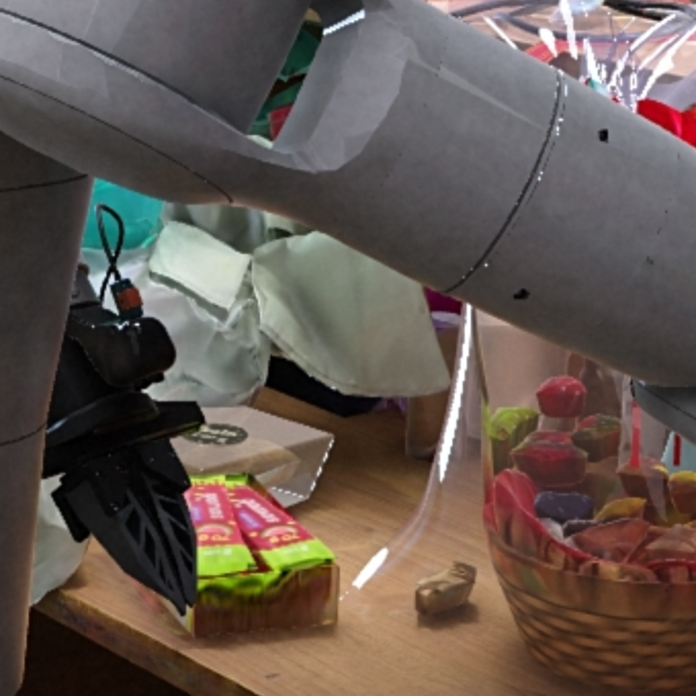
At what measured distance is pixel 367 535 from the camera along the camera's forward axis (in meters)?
1.802

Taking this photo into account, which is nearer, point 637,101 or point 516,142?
point 516,142

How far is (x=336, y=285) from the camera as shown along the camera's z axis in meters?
1.872

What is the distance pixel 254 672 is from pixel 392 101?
0.744 metres

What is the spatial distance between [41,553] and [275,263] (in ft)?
1.053

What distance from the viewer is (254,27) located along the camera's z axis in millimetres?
871

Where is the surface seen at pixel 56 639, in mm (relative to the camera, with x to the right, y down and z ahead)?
(-255, 255, 2267)

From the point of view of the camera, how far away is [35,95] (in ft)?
2.781

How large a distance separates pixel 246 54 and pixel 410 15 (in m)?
0.063

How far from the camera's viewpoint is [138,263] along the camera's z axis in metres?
1.864

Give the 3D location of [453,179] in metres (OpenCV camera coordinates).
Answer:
(0.037, -0.059, 0.889)

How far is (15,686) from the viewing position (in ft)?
3.649

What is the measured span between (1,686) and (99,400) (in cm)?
32.4

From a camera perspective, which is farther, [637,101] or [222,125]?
[637,101]

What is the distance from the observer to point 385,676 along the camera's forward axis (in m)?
1.565

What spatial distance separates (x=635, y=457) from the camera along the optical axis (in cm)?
147.2
